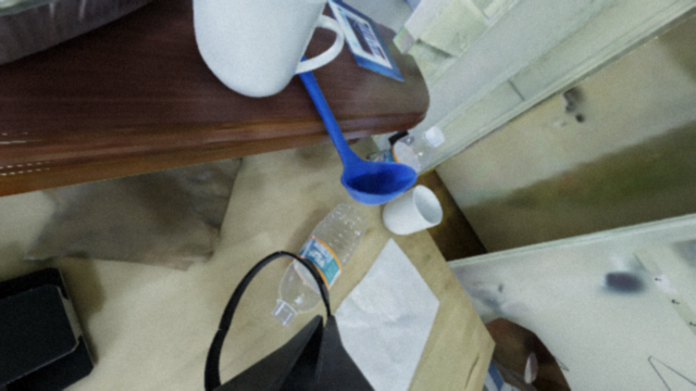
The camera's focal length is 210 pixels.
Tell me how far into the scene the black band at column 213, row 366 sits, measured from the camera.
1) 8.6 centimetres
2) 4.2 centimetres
1
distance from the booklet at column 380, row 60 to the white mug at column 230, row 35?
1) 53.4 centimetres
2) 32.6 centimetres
2
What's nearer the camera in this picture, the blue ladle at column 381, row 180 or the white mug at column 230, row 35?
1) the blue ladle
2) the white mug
2
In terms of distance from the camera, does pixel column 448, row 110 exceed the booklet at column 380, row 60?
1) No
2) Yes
2
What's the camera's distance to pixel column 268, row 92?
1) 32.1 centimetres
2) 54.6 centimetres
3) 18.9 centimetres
3
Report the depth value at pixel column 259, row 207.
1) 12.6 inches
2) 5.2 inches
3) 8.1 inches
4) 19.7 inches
1
